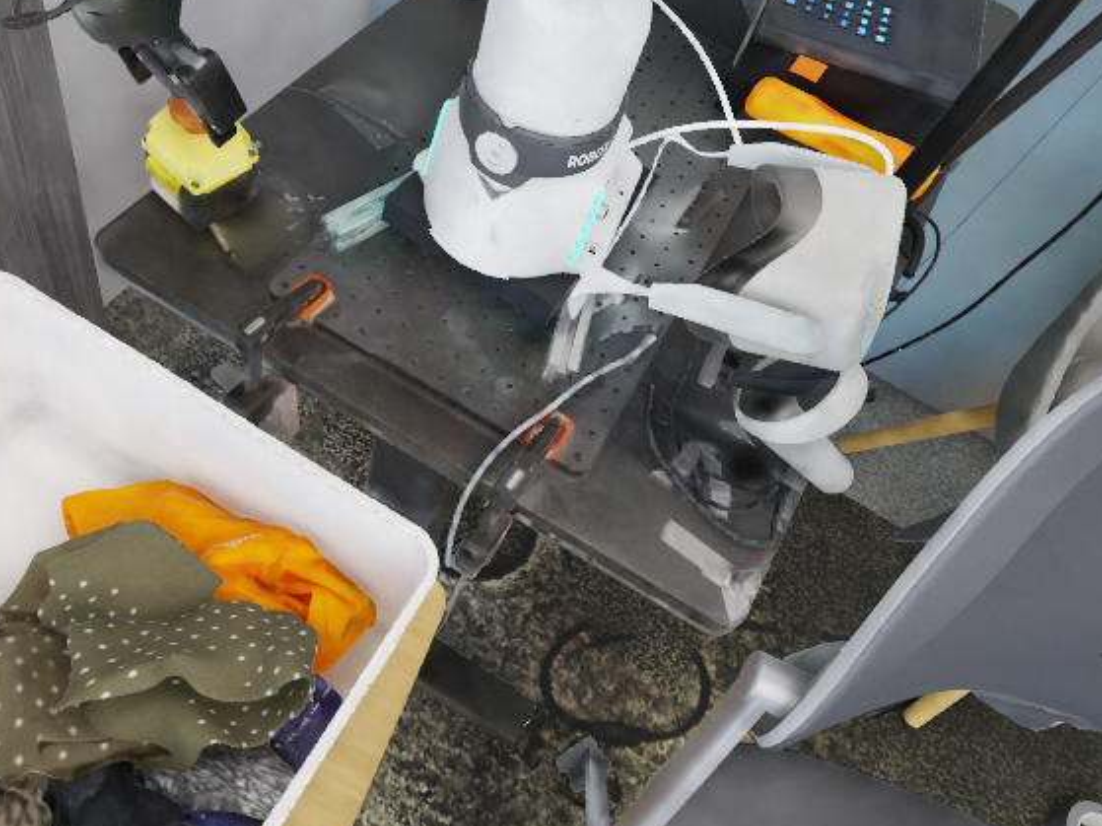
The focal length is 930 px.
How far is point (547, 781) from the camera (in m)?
1.333
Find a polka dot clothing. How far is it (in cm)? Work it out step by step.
Location: (211, 677)
Edges: (49, 582), (278, 729)
Apparent size = √((278 − 49)² + (729 − 582)²) = 272 px
Real size ≈ 17.9 cm
Depth = focal length × real size ÷ apparent size = 930 × 17.9 ÷ 272 = 61.2 cm
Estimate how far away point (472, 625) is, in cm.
143.6
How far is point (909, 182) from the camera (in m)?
0.798
